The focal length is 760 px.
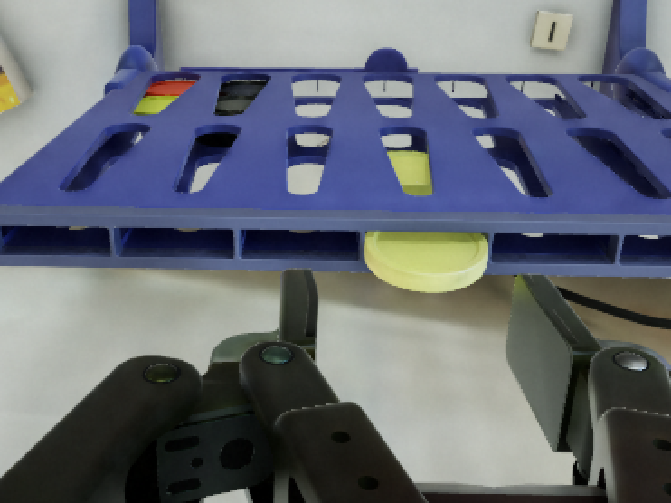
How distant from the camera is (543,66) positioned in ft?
1.413

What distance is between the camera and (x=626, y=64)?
390mm

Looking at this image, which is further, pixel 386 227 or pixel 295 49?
pixel 295 49

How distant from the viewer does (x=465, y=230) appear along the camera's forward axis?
20.6 cm

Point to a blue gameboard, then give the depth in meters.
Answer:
(664,169), 0.247 meters

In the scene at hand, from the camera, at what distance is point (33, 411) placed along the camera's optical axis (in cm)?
35.5

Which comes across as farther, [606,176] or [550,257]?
[606,176]

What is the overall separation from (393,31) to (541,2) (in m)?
0.081

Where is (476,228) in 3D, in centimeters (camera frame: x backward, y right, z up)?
(-20.5, 3.8, 0.6)

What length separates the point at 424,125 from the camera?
0.291m

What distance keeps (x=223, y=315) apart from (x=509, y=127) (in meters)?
0.243

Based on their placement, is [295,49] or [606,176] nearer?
[606,176]

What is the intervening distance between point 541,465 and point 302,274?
28.5 centimetres

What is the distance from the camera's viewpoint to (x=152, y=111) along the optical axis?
33.1cm

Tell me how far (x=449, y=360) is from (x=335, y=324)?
75 millimetres

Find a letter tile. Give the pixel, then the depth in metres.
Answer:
(548, 29), 0.417 metres

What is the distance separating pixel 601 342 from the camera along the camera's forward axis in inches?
5.65

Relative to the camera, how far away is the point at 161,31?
42.2cm

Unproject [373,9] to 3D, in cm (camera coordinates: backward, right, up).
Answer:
(-41.8, 2.1, 13.4)
